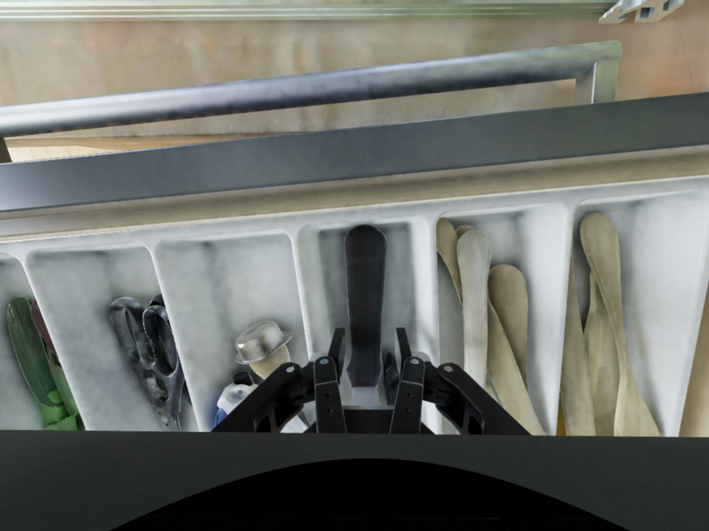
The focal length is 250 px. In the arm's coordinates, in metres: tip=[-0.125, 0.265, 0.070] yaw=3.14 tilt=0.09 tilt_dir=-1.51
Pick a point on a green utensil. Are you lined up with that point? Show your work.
Green utensil: pixel (42, 387)
Going straight down, the gripper lands at: (369, 335)
Error right in the image: about -0.304 m
Error up in the image: about -0.062 m
Image right, in the arm's axes = (cos(yaw), sin(yaw)) = (cos(3.14), sin(3.14)) = (-1.000, 0.002)
Image up, in the arm's axes = (-sin(yaw), cos(yaw)) = (-0.002, -1.000)
Move = error right * image right + error up * image up = -0.304 * (-1.000, 0.002) + (-0.062) * (-0.002, -1.000) = (0.304, 0.061) m
Goal = tip + move = (-0.125, 0.265) + (0.304, 0.061) = (0.179, 0.326) m
Distance to move = sqrt(0.304^2 + 0.061^2) = 0.310 m
Lined up (within 0.02 m)? 0.310 >= 0.02, so no
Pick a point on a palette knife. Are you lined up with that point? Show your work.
Palette knife: pixel (366, 262)
Going straight down, the gripper lands at: (369, 335)
Error right in the image: about -0.003 m
Error up in the image: about 0.058 m
Image right, in the arm's axes = (cos(yaw), sin(yaw)) = (cos(3.14), sin(3.14)) = (-1.000, 0.002)
Image up, in the arm's axes = (-sin(yaw), cos(yaw)) = (-0.002, -1.000)
Move = error right * image right + error up * image up = -0.003 * (-1.000, 0.002) + 0.058 * (-0.002, -1.000) = (0.003, -0.058) m
Goal = tip + move = (-0.125, 0.265) + (0.003, -0.058) = (-0.122, 0.207) m
Distance to move = sqrt(0.003^2 + (-0.058)^2) = 0.058 m
Lined up (within 0.02 m)? 0.058 >= 0.02, so no
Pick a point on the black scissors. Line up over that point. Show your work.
Black scissors: pixel (145, 363)
Going straight down, the gripper lands at: (369, 335)
Error right in the image: about -0.198 m
Error up in the image: about -0.034 m
Image right, in the arm's axes = (cos(yaw), sin(yaw)) = (cos(3.14), sin(3.14)) = (-1.000, 0.002)
Image up, in the arm's axes = (-sin(yaw), cos(yaw)) = (-0.002, -1.000)
Move = error right * image right + error up * image up = -0.198 * (-1.000, 0.002) + (-0.034) * (-0.002, -1.000) = (0.198, 0.034) m
Goal = tip + move = (-0.125, 0.265) + (0.198, 0.034) = (0.073, 0.299) m
Distance to move = sqrt(0.198^2 + 0.034^2) = 0.201 m
Lined up already (within 0.02 m)? 0.201 >= 0.02, so no
